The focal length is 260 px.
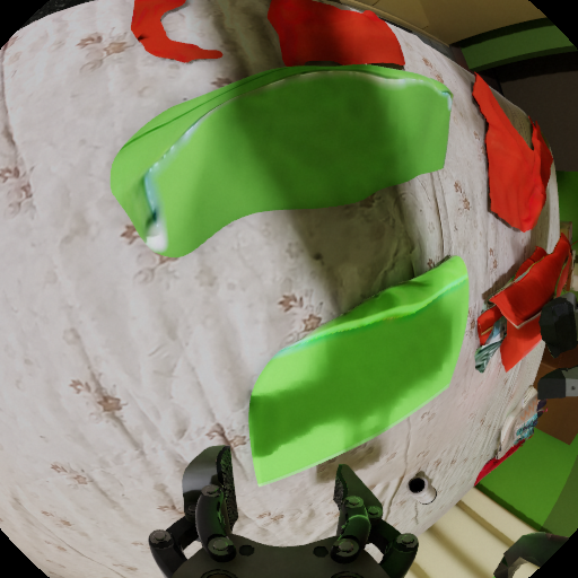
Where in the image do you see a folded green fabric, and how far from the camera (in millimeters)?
(194, 148), 107 millimeters

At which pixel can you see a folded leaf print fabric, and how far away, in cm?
[500, 333], 27.6 cm

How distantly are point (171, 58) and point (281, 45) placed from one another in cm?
7.9

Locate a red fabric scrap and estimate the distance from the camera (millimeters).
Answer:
[308, 18], 123 millimeters

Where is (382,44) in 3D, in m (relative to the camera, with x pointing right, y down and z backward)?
(0.081, -0.212, -0.142)

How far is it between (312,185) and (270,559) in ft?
0.612

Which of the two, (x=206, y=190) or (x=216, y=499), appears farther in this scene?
(x=206, y=190)

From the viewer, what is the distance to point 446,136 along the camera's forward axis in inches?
7.52

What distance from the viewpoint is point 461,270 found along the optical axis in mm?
207

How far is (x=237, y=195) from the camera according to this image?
137 millimetres

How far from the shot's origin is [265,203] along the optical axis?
0.151 m

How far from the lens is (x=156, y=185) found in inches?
4.59

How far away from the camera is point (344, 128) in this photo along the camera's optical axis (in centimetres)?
13.2

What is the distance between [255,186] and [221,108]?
0.049 m

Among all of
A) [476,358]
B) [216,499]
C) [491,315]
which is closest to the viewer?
[216,499]

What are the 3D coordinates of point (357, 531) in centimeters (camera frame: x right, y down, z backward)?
(2.4, 8.6, -6.1)

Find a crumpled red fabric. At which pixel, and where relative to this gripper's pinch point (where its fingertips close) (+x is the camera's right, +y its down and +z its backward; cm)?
(519, 209), offset (37.5, -24.4, -14.8)

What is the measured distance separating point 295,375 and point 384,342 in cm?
7.6

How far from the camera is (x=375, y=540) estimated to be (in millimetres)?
73

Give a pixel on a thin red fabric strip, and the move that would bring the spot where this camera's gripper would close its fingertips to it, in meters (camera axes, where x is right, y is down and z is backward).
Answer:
[155, 31], offset (-0.087, -0.289, 0.044)

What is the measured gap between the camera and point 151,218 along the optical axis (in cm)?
12.5

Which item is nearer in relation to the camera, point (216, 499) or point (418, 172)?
point (216, 499)
